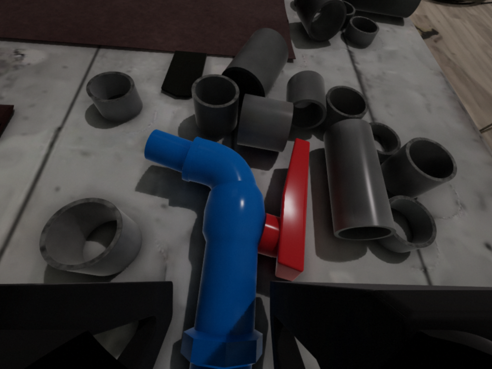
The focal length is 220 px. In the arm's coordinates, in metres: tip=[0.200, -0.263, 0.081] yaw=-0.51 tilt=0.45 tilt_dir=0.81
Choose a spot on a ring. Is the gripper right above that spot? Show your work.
Ring: pixel (363, 27)
Going straight down, the gripper lands at: (221, 298)
Error right in the picture ≈ 0.112 m
Error up in the picture ≈ 0.215 m
Picture right, in the arm's axes = (cos(yaw), sin(yaw)) = (cos(-0.51), sin(-0.51)) = (0.873, -0.488)
Picture up, in the arm's axes = (-sin(yaw), cos(yaw)) = (0.488, 0.873)
Move = error right × picture right + error up × picture up = 0.112 × (0.873, -0.488) + 0.215 × (0.488, 0.873) = (0.203, 0.133) m
New position = tip + move = (0.200, -0.263) + (0.203, 0.133) = (0.403, -0.130) m
Distance to move = √(0.203² + 0.133²) = 0.243 m
Lined up (within 0.02 m)? 0.243 ≥ 0.02, so no
